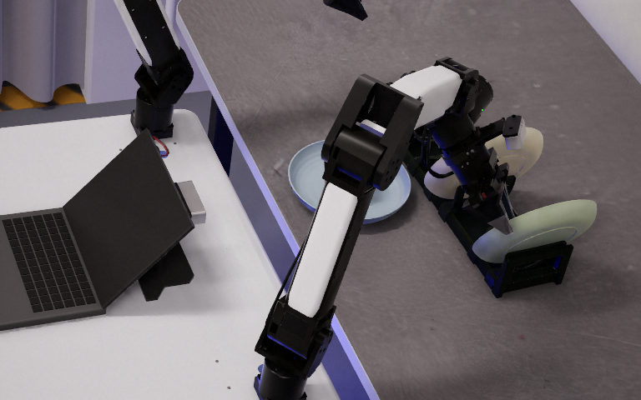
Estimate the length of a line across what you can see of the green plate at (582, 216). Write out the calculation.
Real size ≈ 18.8 cm
Edge pixels: (472, 250), (596, 211)
Apparent size = √((596 - 472)² + (250 - 211)²) = 130 px
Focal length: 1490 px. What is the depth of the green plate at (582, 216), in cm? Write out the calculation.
Distance = focal length · real size / apparent size = 1490 · 18.8 / 130 = 215.5 cm
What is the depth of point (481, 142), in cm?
204.7
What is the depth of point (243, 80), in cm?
254.6
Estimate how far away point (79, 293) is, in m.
2.075
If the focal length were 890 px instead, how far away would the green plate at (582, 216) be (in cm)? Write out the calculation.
Distance = focal length · real size / apparent size = 890 · 18.8 / 130 = 128.7 cm
